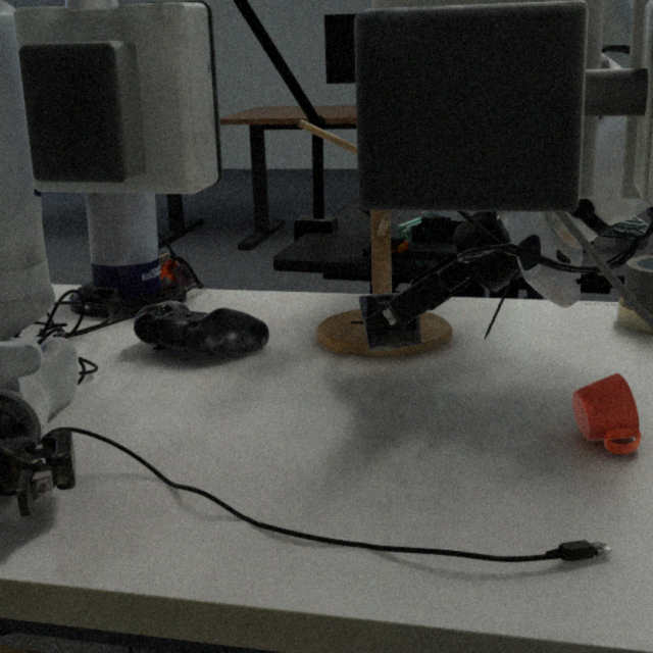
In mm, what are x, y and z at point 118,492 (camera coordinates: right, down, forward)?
(-171, 136, 790)

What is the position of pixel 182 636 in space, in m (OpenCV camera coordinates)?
(-0.097, 0.208, 0.645)

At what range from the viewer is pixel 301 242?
5.402ft

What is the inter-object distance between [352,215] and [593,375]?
938mm

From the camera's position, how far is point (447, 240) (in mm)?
1587

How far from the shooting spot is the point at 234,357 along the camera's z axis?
3.625ft

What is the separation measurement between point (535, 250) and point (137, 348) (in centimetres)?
51.7

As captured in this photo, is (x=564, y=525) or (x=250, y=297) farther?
(x=250, y=297)

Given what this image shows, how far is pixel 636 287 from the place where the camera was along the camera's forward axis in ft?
3.738

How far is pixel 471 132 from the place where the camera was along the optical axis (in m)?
0.462

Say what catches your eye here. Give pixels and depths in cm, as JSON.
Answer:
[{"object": "red cup", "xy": [617, 414], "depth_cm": 82.7}, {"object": "black game controller", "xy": [159, 319], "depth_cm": 110.0}]

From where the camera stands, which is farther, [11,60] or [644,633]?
[11,60]

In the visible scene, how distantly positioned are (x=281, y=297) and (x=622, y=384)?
0.610 meters

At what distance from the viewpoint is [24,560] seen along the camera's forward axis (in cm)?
69.1

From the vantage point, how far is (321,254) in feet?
5.097

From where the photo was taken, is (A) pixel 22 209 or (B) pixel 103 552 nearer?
(B) pixel 103 552

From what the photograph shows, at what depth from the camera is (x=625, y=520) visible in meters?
0.718

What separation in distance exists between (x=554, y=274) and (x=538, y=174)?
0.399 meters
